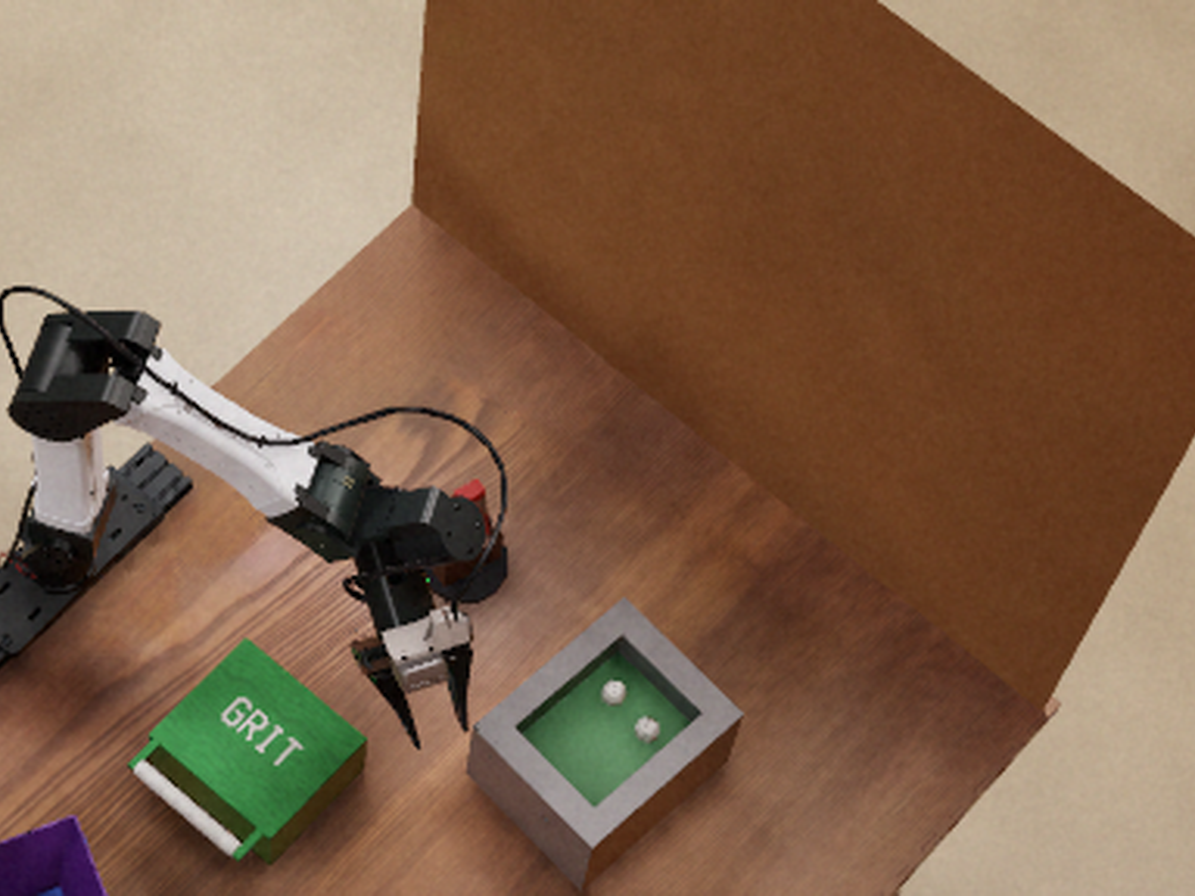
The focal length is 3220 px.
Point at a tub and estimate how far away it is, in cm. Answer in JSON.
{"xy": [527, 745], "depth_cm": 289.1}
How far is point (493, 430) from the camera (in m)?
3.165
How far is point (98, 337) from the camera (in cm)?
268.1
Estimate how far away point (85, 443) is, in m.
2.775
